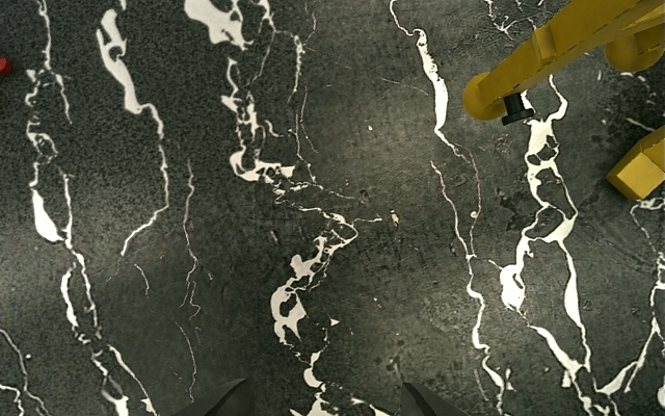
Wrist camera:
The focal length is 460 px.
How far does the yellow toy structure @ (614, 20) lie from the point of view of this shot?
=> 9.6 centimetres
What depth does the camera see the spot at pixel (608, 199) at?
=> 21.7 centimetres
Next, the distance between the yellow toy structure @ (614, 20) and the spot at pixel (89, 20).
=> 22.6 centimetres
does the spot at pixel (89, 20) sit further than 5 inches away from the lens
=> Yes
